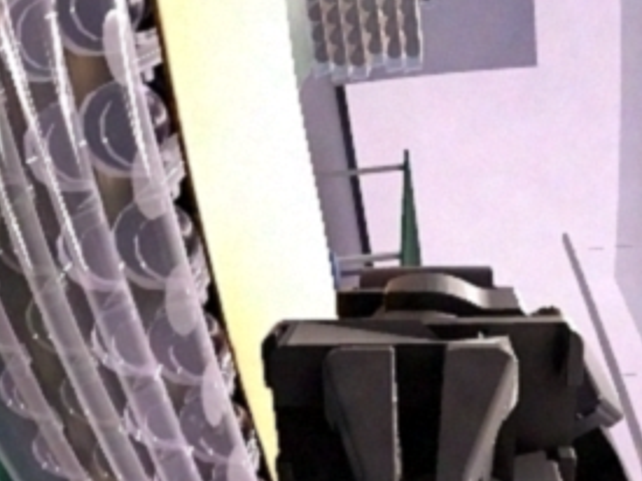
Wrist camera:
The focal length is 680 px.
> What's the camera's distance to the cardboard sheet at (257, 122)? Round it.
41cm.
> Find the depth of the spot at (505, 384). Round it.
17cm.
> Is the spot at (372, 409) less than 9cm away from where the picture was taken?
No.
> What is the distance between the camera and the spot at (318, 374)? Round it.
20cm.
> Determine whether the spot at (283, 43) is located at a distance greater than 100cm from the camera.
No.
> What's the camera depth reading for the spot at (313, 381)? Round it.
20cm.
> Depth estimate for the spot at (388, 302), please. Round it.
25cm.
